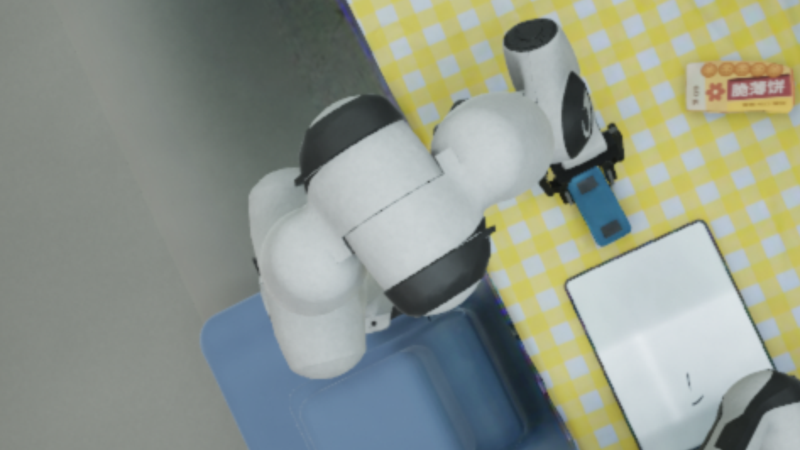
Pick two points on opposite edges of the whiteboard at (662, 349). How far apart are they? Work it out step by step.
Physical size ~ 23.1 cm
Edge pixels: (605, 376), (749, 309)
Size in pixels = sqrt((749 - 605)**2 + (376 - 309)**2) = 159 px
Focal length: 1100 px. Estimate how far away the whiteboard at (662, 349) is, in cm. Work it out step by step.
Depth = focal length * physical size / size in pixels = 1100 * 23.1 / 159 = 159.8 cm
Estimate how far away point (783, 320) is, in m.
1.613
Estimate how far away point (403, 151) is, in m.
0.998
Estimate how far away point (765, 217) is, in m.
1.621
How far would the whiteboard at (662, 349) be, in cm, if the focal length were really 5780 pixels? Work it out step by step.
Depth = focal length * physical size / size in pixels = 5780 * 23.1 / 159 = 839.7 cm
